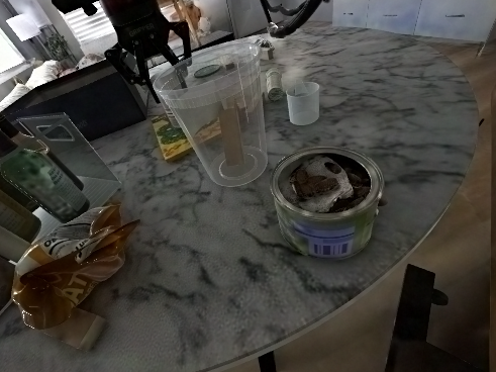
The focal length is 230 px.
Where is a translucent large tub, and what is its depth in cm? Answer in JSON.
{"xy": [199, 90], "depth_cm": 19.5}
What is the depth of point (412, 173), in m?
0.235
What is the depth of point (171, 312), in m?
0.201
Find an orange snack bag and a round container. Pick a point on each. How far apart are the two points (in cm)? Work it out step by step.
Orange snack bag: pixel (42, 267), depth ≈ 17.6 cm
Round container: pixel (296, 227), depth ≈ 18.2 cm
Gap across the image ≈ 20.1 cm
Depth gap = 18.2 − 17.6 = 0.6 cm
Straight-line distance = √(gap across the image² + depth gap²) = √(20.1² + 0.6²) = 20.1 cm
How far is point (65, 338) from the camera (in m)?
0.195
